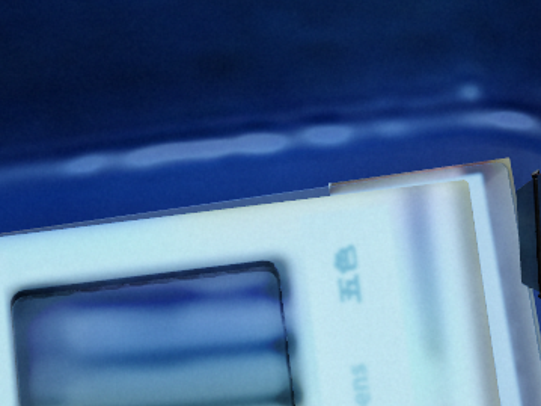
Pixel (94, 129) lies at roughly 77.4cm from the camera.
The distance from the camera to pixel (401, 159) is 77.7cm.
The actual distance between pixel (107, 83) and pixel (401, 159) is close to 6.5cm.
